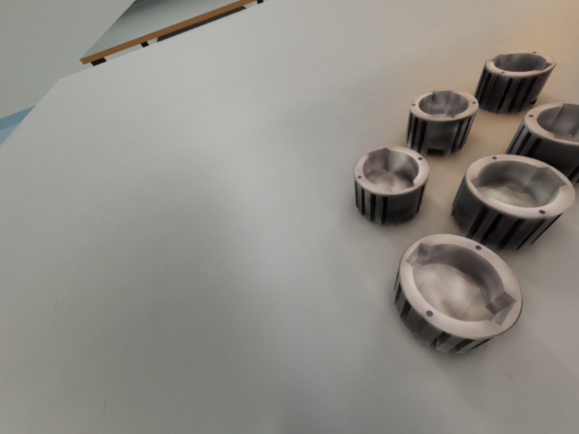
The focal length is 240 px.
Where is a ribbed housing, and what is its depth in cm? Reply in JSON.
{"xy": [496, 209], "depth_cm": 13.4}
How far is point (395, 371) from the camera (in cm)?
12.8
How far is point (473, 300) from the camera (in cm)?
12.9
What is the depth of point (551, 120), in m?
0.181
